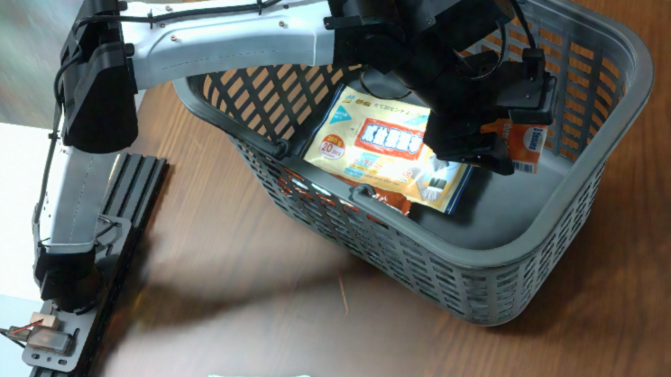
Give me the range from the camera to pixel 258,139. [centimetres] Leave out the unit.
102.7
Give me the range from the camera to pixel 164,308. [centimetres] Leave out the unit.
126.9
Give me the range from the camera to the grey plastic basket at 518,253. [centimetres] Leave out the unit.
92.0
Give me the range from the camera to pixel 293,49. [centimetres] Leave out the unit.
92.2
Give me the range from the camera to pixel 376,297. [centimetres] Leave out the unit.
123.0
Give me the range from the camera to pixel 131,243. [centimetres] Leave out the unit.
129.9
If I'm looking through this camera, how far away is pixel 457,9 (centimetres)? Leave out the unit.
94.2
